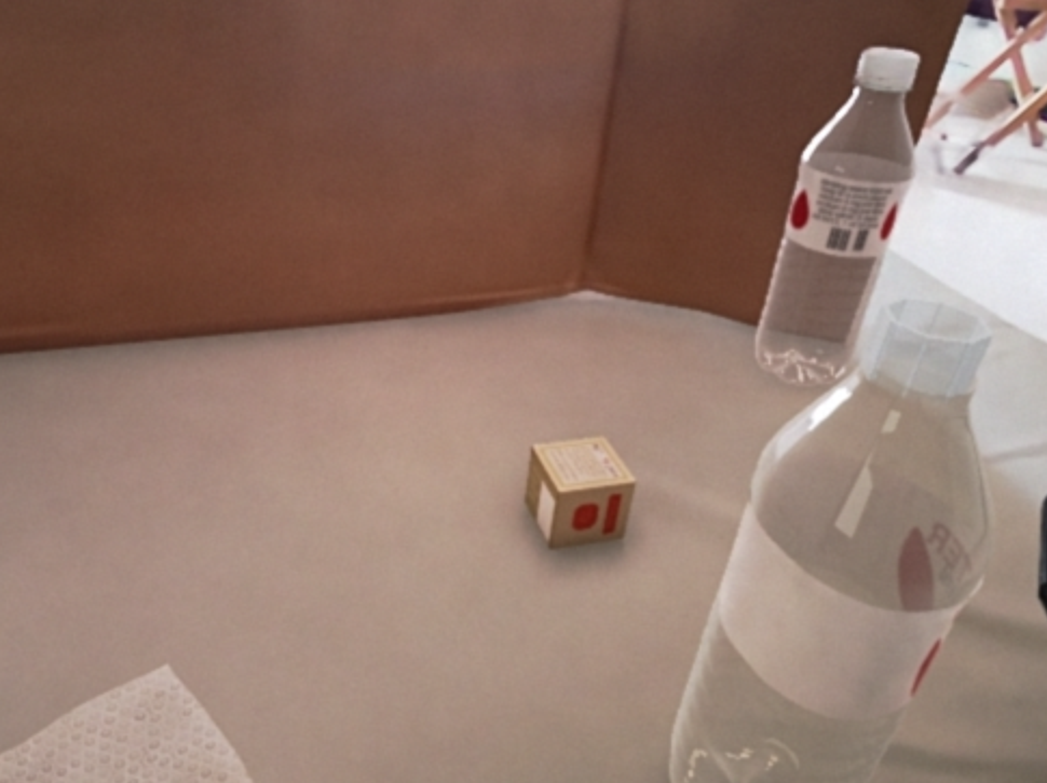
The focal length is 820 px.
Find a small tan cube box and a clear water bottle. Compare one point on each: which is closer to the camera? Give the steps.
Small tan cube box: pixel (562, 477), depth ≈ 44.4 cm
Clear water bottle: pixel (851, 652), depth ≈ 23.4 cm
Comparison: 23.4 < 44.4
Answer: clear water bottle
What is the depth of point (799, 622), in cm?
24.1
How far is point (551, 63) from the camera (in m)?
0.603
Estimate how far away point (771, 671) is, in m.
0.255
